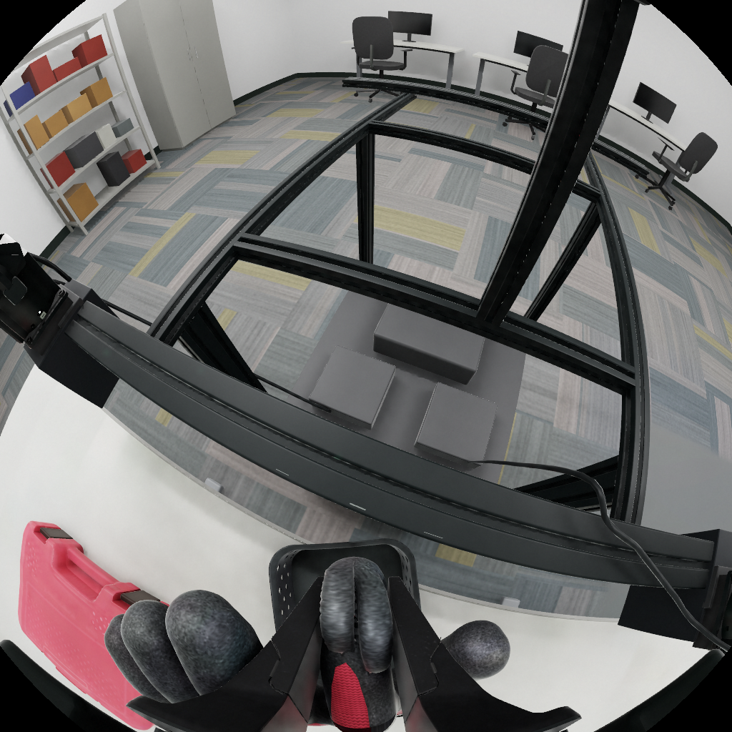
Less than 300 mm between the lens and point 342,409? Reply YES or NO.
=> NO.
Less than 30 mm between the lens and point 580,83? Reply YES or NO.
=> NO.
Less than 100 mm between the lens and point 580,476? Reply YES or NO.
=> NO.
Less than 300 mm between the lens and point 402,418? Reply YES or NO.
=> NO.
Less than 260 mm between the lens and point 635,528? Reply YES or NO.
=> YES.
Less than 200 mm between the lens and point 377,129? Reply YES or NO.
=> NO.
